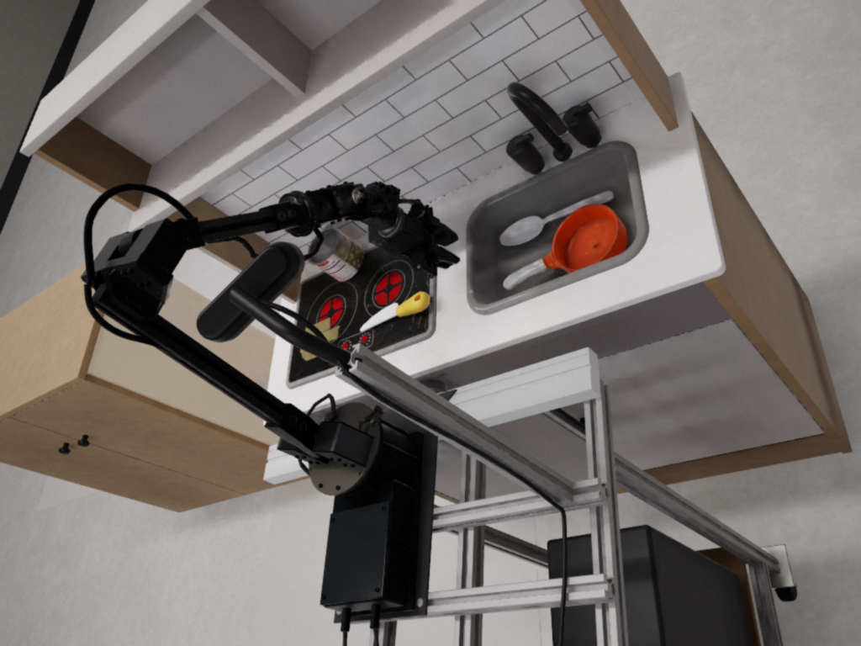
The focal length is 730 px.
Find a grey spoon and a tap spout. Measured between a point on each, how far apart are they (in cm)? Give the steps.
Grey spoon: at (531, 226), depth ≈ 96.7 cm
Tap spout: at (549, 132), depth ≈ 89.2 cm
Gap across the image ≈ 10.6 cm
Depth gap = 96.7 - 89.2 = 7.5 cm
Total distance = sqrt(gap across the image^2 + depth gap^2) = sqrt(10.6^2 + 7.5^2) = 13.0 cm
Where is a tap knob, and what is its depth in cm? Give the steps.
Pixel: (522, 146)
Edge pixels: (512, 137), (540, 165)
Size in pixels = sqrt((540 - 512)^2 + (165 - 137)^2) = 40 px
Actual size ≈ 5.0 cm
Distance = focal length * actual size / size in pixels = 730 * 5.0 / 40 = 91.2 cm
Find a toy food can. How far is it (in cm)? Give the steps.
Pixel: (331, 258)
Edge pixels: (326, 273), (348, 236)
Size in pixels = sqrt((348 - 326)^2 + (273 - 236)^2) = 43 px
Actual size ≈ 6.3 cm
Distance = focal length * actual size / size in pixels = 730 * 6.3 / 43 = 107.0 cm
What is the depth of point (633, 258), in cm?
79.1
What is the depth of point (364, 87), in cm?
74.4
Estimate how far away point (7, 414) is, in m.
1.48
